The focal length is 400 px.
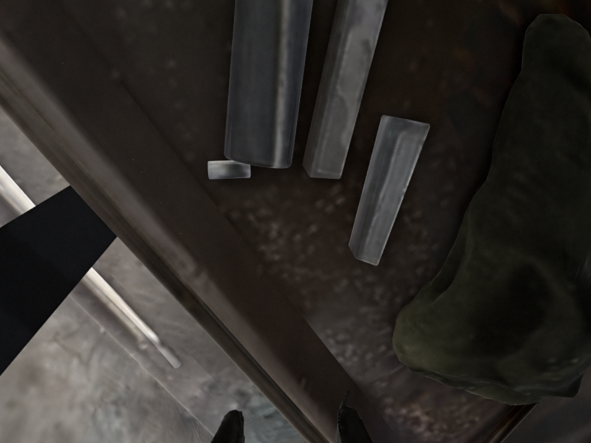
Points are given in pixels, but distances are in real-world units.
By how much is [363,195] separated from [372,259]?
2.4 centimetres

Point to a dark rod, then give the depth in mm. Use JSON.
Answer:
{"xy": [512, 418], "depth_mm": 191}

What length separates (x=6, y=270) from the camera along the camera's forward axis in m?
0.203

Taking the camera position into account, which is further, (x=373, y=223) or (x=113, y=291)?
(x=113, y=291)

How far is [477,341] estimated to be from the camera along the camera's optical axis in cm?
13.8

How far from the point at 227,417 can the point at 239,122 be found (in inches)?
3.13

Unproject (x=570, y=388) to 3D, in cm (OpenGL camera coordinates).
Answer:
(10.3, -6.3, -15.0)

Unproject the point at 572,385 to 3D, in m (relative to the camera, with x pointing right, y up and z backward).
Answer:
(0.104, -0.062, -0.150)

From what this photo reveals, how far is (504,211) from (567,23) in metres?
0.060

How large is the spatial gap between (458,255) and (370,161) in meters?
0.050

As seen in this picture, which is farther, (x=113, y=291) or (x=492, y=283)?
(x=113, y=291)

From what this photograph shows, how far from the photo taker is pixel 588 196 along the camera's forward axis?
126mm

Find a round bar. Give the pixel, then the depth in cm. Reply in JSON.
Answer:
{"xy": [260, 15], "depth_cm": 10.9}

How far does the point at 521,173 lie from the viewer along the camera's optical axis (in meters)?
0.130

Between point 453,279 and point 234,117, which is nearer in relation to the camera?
point 234,117

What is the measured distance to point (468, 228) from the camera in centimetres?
14.8

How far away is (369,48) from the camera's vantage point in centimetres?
12.1

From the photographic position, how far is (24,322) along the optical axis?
0.638 feet

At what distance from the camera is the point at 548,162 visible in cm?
12.7
